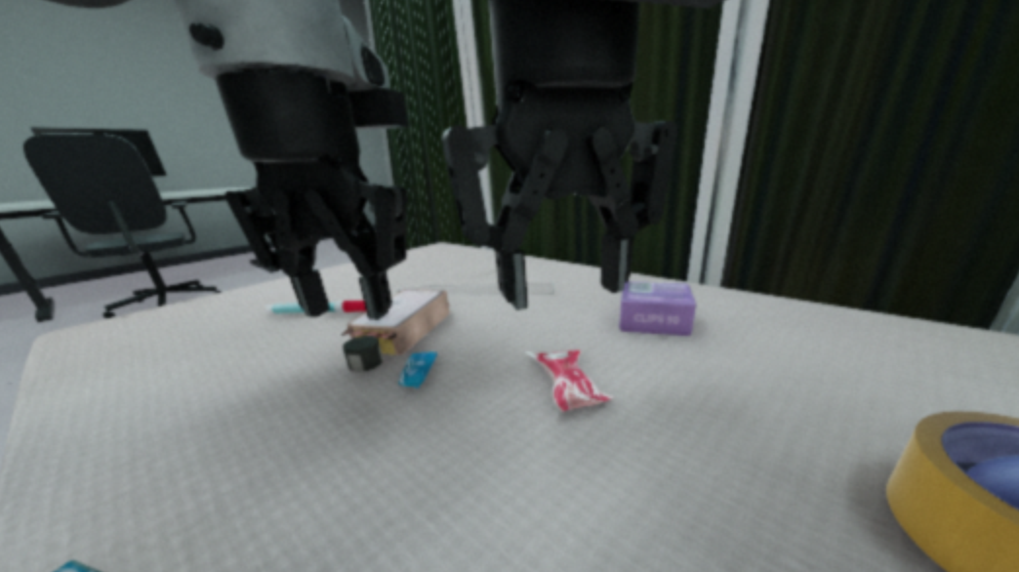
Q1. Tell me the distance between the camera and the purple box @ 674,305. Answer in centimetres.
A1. Estimated at 36.2 cm.

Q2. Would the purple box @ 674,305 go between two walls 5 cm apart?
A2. no

